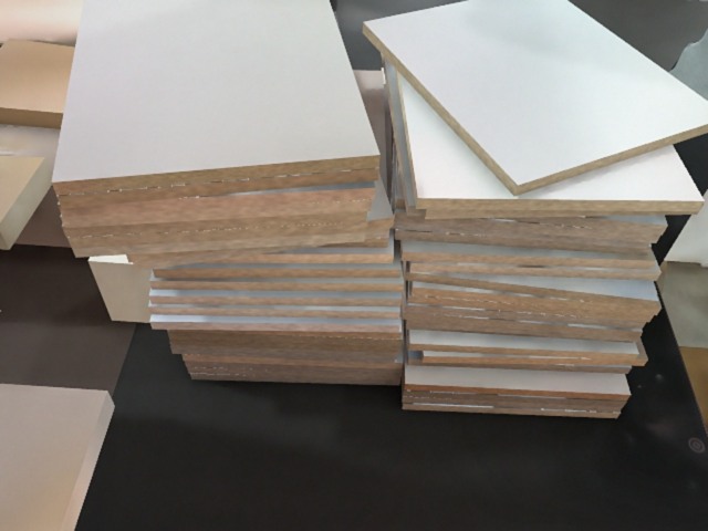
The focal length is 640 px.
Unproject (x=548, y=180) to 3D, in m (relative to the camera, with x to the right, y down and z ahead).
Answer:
(0.160, -0.070, 0.529)

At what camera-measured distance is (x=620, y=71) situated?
24.89 inches

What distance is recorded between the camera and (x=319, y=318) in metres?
0.615

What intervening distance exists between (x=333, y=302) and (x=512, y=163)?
0.206 meters

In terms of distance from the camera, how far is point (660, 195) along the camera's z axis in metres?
0.532

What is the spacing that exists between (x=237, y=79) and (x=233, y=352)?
284 mm

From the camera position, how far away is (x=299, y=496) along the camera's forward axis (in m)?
0.639

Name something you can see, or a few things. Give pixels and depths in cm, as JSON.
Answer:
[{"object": "particleboard panel", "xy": [227, 236], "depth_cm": 52.0}]

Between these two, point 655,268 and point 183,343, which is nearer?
point 655,268

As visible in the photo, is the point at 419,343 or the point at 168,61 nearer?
the point at 168,61

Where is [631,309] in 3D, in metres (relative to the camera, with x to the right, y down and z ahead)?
(0.267, 0.042, 0.618)

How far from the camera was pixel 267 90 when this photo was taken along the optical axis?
53.5cm

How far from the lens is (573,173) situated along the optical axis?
1.765 feet

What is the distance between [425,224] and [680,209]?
214 millimetres

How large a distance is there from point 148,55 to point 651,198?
0.444 meters

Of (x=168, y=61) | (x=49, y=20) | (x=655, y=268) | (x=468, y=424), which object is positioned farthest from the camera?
(x=49, y=20)

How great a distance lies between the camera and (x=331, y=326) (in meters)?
0.614

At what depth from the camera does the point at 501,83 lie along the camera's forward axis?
1.996 ft
